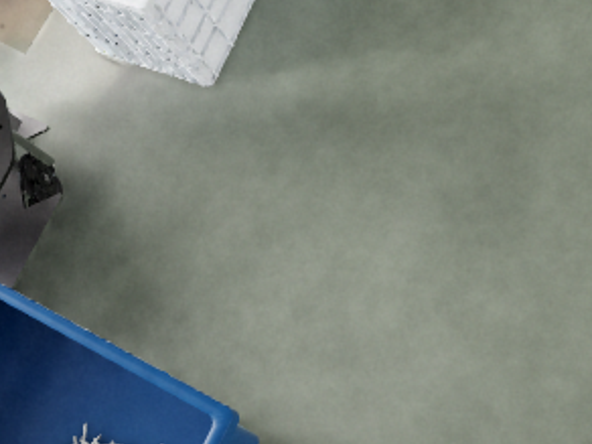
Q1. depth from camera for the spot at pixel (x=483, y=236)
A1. 1.81 m.

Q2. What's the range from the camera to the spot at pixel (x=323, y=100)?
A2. 2.01 m.

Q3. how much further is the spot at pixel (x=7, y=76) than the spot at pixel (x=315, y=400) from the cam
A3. 0.50 m.

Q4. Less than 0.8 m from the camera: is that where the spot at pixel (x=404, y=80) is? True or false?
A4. False.

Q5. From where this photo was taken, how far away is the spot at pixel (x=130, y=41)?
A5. 2.05 m.

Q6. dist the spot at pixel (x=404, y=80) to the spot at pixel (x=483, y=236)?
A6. 0.37 m.

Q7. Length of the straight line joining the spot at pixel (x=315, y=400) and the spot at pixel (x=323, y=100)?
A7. 0.63 m.

